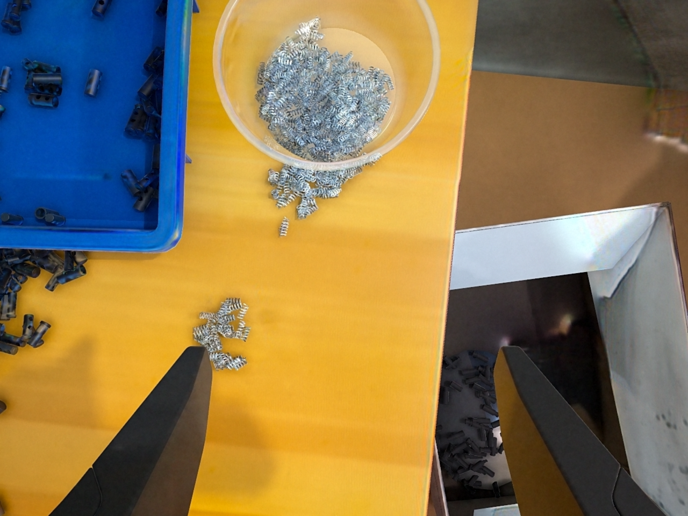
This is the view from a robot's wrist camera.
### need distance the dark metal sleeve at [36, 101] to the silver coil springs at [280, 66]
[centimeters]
17.5 cm

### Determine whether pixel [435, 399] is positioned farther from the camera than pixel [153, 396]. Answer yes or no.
yes

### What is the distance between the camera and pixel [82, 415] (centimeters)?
40.7 cm

